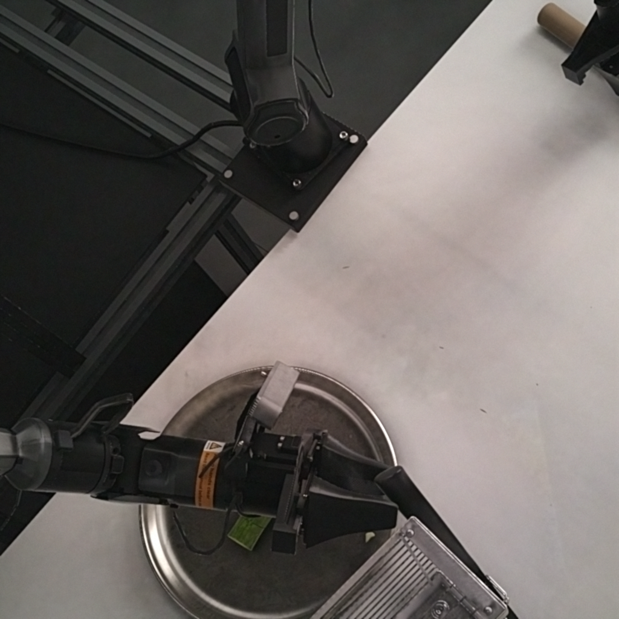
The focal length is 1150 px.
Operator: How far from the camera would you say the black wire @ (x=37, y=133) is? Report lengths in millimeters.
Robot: 1374 millimeters.
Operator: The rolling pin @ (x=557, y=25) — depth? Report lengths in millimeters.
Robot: 1195 millimeters.
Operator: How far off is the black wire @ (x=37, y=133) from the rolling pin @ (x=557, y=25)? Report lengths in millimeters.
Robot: 612 millimeters.
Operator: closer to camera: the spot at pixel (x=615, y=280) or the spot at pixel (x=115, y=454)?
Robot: The spot at pixel (x=115, y=454).
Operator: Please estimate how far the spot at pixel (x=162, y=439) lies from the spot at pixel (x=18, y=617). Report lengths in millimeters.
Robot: 320 millimeters.
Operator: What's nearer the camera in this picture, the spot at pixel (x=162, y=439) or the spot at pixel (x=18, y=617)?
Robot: The spot at pixel (x=162, y=439).
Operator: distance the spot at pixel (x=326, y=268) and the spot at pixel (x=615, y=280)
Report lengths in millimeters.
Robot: 290 millimeters.
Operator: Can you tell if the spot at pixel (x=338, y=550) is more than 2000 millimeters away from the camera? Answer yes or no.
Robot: No.
